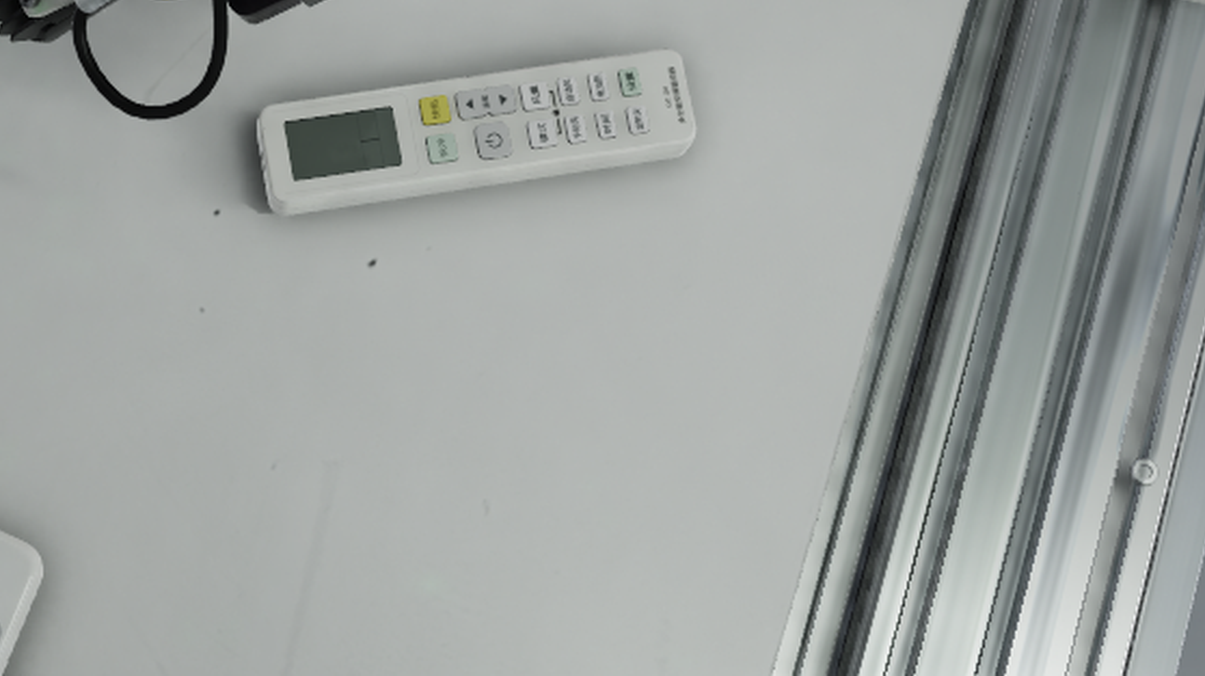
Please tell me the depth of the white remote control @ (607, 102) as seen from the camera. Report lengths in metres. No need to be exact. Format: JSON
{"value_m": 1.07}

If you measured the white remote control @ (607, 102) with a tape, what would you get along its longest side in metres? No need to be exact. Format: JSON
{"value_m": 0.15}

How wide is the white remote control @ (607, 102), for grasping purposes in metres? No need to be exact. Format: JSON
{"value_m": 0.04}

